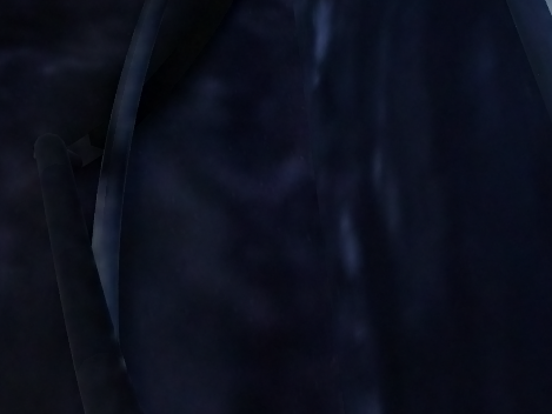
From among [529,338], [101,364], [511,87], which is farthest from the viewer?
[511,87]

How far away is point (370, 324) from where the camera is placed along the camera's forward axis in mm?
237

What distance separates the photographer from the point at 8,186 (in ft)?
0.72

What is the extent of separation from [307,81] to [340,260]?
93 mm

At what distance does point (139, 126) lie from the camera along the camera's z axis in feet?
0.85

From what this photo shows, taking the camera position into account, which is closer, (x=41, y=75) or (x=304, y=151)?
(x=41, y=75)

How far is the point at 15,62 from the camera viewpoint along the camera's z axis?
247 mm

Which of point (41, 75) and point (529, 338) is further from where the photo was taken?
point (41, 75)

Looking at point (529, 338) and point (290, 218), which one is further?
point (290, 218)

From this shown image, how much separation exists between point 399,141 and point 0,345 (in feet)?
0.46

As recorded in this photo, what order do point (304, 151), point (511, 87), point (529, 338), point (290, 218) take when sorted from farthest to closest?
point (304, 151) → point (290, 218) → point (511, 87) → point (529, 338)

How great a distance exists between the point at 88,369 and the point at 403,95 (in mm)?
164

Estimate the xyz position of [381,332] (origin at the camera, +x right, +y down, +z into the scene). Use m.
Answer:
(0.033, 0.039, 0.231)

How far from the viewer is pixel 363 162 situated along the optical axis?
0.26 metres

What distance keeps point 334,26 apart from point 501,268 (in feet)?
0.49

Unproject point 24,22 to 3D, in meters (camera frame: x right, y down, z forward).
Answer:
(-0.092, -0.067, 0.258)

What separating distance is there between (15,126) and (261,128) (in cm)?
9.9

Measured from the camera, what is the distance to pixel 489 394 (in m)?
0.19

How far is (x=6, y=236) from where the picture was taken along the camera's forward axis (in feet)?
0.69

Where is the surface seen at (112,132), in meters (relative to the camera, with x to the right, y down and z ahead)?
(-0.054, -0.024, 0.234)

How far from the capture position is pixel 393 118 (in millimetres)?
252

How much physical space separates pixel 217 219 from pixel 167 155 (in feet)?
0.10

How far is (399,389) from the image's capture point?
21.7 centimetres
